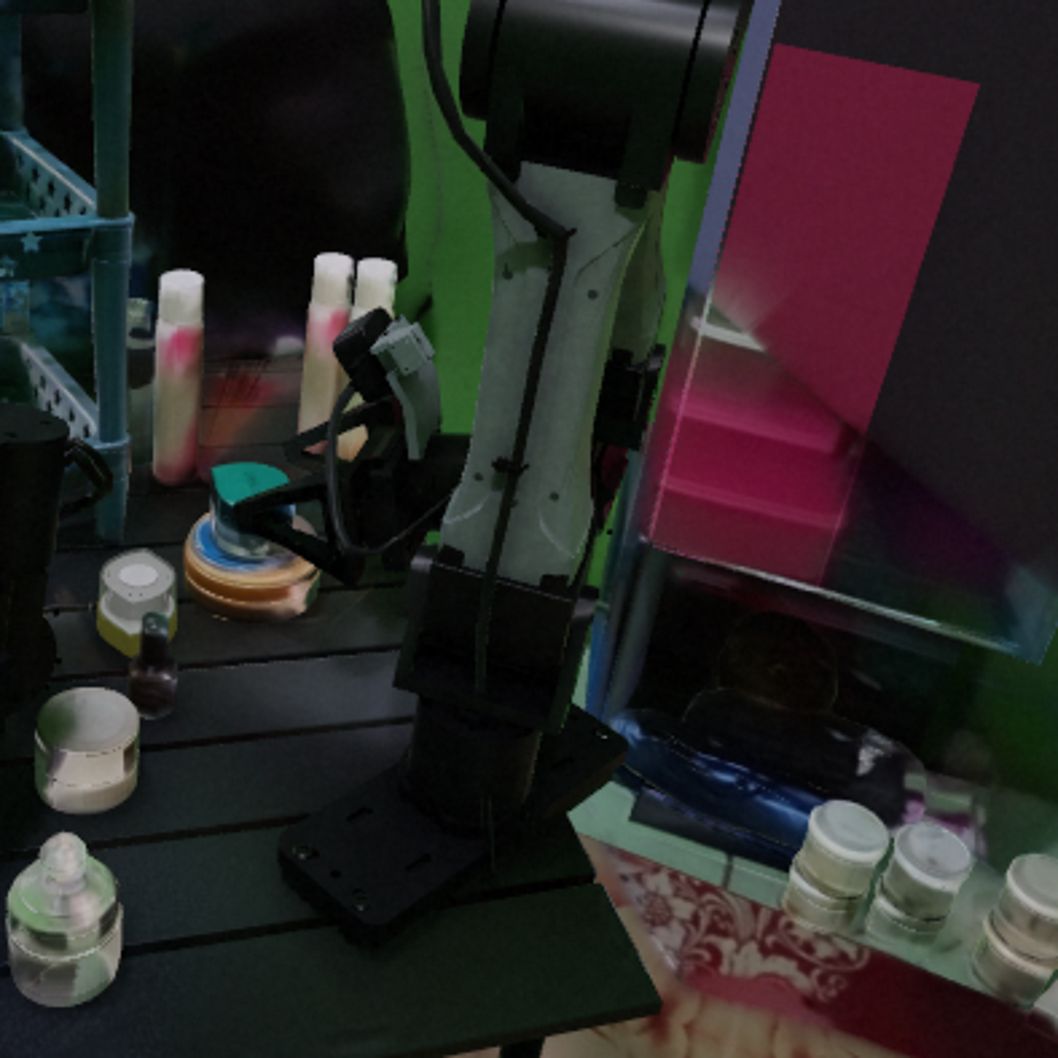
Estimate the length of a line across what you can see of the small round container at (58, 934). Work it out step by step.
Real span ≈ 4.5 cm
Edge pixels: (8, 934), (120, 934)
Apparent span = 120 - 8 = 112 px
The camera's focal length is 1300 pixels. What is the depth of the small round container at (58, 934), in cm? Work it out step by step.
Depth = focal length * real span / apparent span = 1300 * 4.5 / 112 = 52.2 cm
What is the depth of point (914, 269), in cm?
109.0
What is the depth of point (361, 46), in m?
1.116
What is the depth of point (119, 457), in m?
0.805
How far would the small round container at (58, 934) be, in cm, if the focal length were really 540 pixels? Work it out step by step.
Depth = focal length * real span / apparent span = 540 * 4.5 / 112 = 21.7 cm
